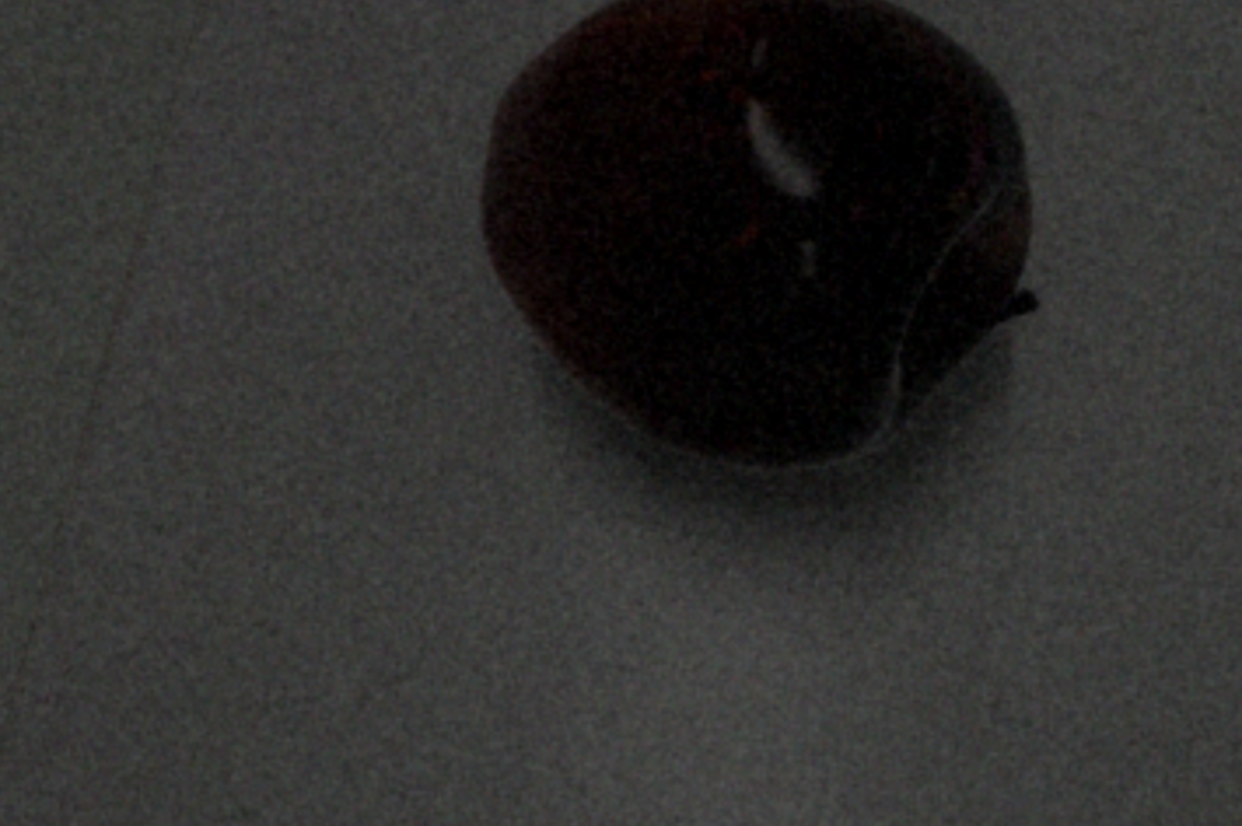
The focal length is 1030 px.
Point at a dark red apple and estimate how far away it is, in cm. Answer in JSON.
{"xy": [701, 173], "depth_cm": 14.0}
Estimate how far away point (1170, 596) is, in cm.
18.1
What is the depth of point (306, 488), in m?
0.224
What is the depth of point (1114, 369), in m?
0.194
